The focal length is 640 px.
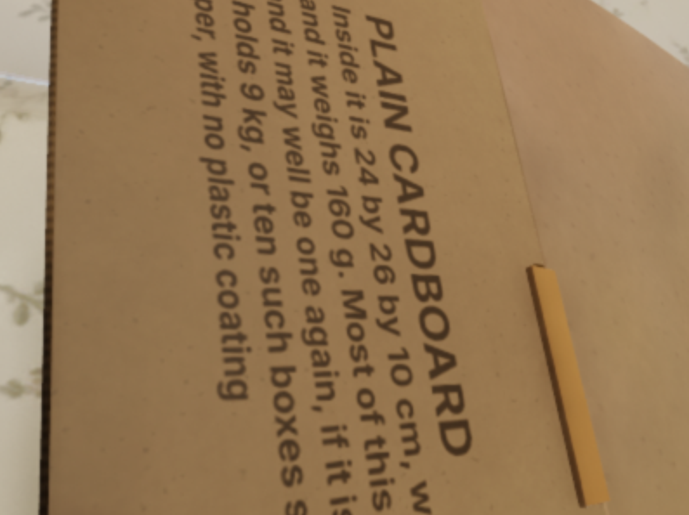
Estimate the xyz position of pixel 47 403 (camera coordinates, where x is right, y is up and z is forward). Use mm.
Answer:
(-39, -19, 90)

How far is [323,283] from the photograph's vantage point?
0.115 metres

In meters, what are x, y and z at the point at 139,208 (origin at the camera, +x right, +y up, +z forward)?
(-0.032, 0.008, 0.106)

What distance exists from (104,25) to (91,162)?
0.091 feet

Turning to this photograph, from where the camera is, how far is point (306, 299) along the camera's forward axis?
0.112 meters

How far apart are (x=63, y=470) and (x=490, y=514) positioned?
0.068 metres

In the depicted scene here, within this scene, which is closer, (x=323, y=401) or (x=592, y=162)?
(x=323, y=401)

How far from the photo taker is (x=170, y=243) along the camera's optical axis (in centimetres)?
10.6

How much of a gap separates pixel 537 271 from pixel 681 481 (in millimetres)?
65

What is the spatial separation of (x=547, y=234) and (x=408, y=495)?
74 millimetres

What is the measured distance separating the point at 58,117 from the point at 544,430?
0.102m

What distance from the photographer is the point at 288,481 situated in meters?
0.098

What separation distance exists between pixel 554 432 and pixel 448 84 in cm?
8.2

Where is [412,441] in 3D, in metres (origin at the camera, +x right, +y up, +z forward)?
(0.012, -0.032, 0.110)

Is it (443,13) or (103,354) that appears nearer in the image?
(103,354)

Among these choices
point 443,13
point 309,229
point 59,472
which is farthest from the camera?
point 443,13

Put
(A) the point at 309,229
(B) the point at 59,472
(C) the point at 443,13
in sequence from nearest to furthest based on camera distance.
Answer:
(B) the point at 59,472 → (A) the point at 309,229 → (C) the point at 443,13

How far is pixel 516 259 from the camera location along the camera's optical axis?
138 millimetres

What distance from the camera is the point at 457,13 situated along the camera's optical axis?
6.40 inches

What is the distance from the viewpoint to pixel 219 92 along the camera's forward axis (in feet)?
0.400

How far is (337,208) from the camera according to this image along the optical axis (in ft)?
0.403

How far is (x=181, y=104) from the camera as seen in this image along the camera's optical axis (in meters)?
0.118

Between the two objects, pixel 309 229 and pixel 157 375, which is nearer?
pixel 157 375
